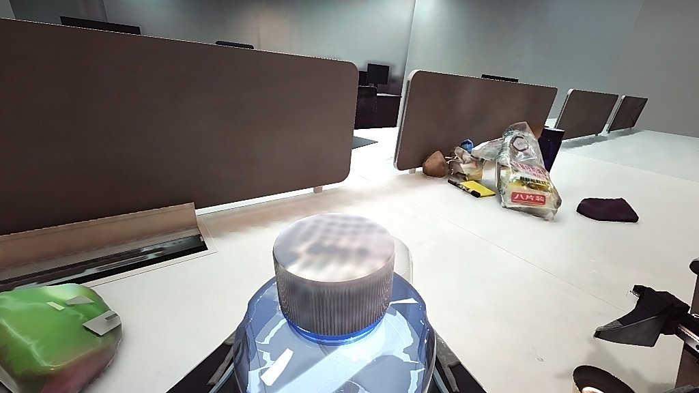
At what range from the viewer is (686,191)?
3.599 ft

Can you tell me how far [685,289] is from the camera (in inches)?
20.27

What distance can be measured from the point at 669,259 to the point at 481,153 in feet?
1.580

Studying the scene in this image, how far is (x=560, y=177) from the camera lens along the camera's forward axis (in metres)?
1.120

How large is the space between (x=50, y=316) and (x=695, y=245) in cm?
123.5

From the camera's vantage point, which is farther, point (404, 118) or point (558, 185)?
point (558, 185)

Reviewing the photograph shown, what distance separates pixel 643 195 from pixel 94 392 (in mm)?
1527

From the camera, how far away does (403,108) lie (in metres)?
0.862

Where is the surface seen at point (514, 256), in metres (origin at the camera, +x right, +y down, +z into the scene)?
(0.339, 0.124, 0.566)

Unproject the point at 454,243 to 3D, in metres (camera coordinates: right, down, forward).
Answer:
(0.227, 0.102, 0.592)

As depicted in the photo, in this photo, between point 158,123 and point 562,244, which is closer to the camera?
point 158,123

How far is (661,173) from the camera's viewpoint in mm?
1333

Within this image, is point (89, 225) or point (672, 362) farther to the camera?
point (89, 225)

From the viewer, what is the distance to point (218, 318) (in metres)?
0.369

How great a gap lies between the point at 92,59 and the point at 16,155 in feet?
0.591

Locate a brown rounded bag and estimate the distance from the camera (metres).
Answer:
[437, 169], 0.972 metres

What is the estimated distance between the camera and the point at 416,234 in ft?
2.015

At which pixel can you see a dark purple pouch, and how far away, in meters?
(598, 209), 0.796 meters

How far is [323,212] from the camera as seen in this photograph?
2.201ft
